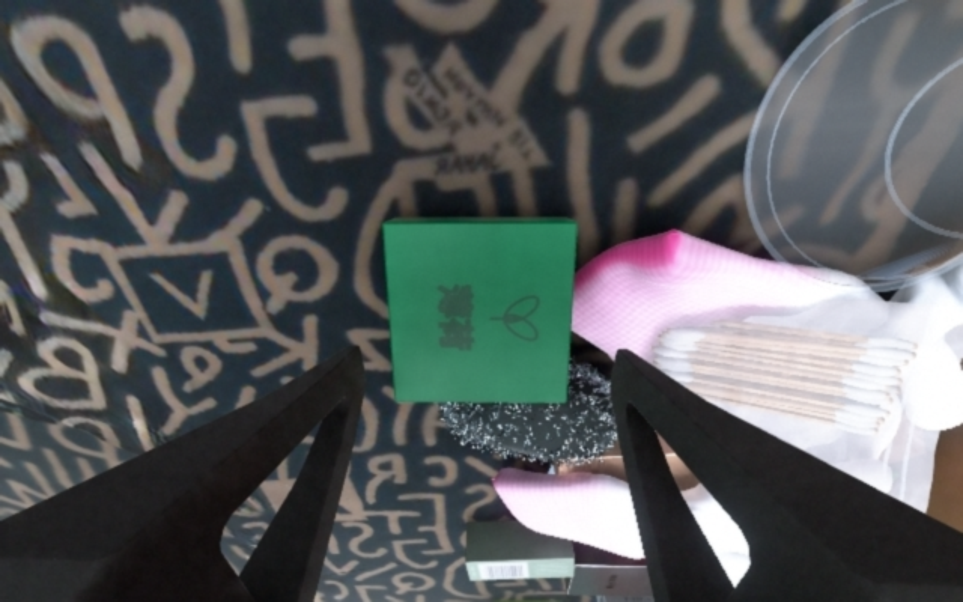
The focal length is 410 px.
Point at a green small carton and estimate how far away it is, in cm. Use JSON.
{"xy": [498, 322], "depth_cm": 13.1}
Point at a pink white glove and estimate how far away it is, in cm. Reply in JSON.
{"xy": [546, 507], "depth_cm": 18.6}
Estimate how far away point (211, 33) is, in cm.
11.3
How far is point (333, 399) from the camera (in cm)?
9.8
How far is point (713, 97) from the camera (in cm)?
11.9
